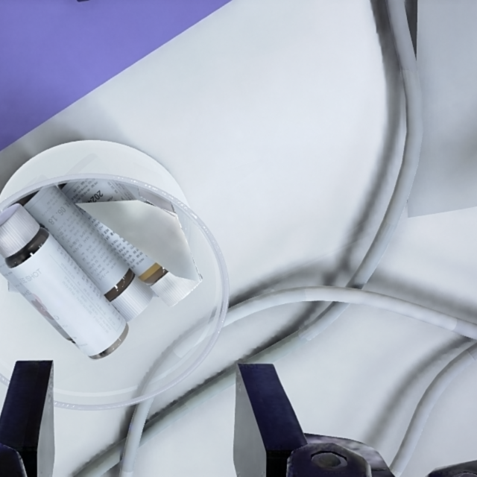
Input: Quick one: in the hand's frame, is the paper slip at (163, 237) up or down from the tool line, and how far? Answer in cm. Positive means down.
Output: 2.4
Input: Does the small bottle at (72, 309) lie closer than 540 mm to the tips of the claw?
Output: Yep
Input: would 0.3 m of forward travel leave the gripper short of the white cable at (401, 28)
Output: Nope
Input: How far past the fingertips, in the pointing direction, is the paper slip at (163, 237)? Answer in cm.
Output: 22.1
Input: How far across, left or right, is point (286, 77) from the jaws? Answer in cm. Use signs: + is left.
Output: -7.7
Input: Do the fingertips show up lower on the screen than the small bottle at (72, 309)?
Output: Yep
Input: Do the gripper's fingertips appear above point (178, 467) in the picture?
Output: Yep
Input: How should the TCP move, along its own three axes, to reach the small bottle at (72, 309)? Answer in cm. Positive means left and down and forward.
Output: [2.3, 5.4, 21.0]
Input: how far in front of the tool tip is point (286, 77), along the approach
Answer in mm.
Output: 265
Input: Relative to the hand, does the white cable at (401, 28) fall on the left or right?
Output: right
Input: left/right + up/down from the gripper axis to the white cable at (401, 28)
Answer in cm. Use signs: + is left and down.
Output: [-12.3, -6.5]
